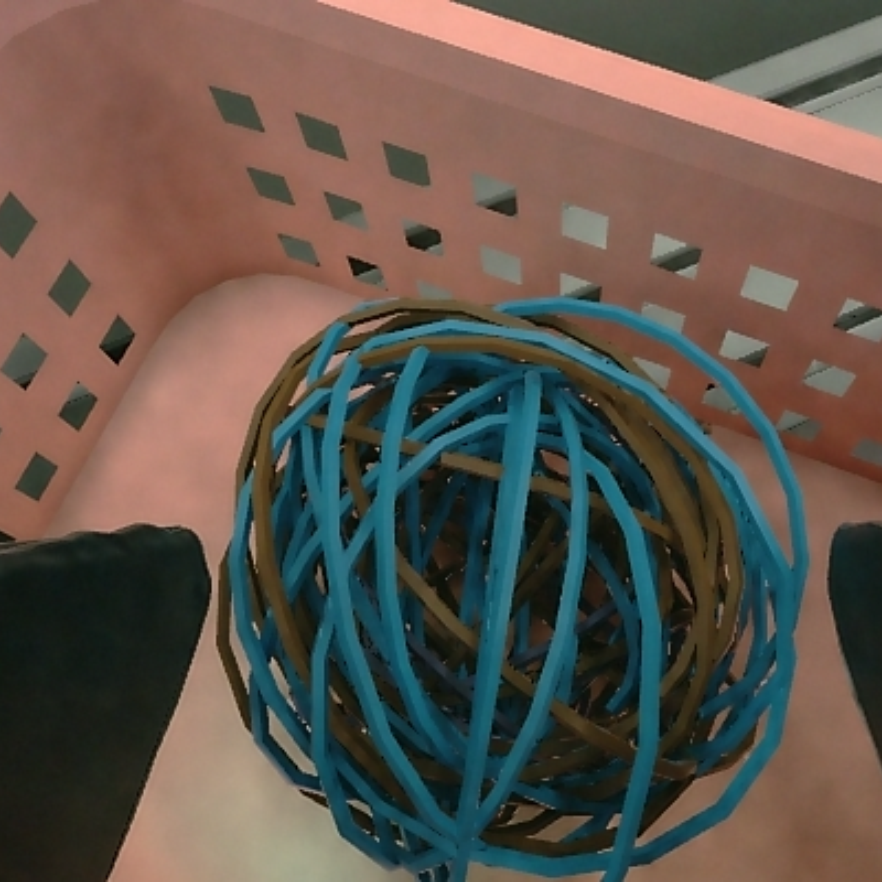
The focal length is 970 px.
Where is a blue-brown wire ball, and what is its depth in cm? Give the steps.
Location: (349, 647)
Edges: (218, 589), (804, 589)
Span in pixels = 804 - 218 = 586 px
Physical span ≈ 7.7 cm
Distance from the camera = focal length * physical span / span in pixels = 970 * 7.7 / 586 = 12.7 cm
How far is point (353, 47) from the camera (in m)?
0.14
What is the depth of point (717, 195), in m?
0.14
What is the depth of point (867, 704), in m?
0.11
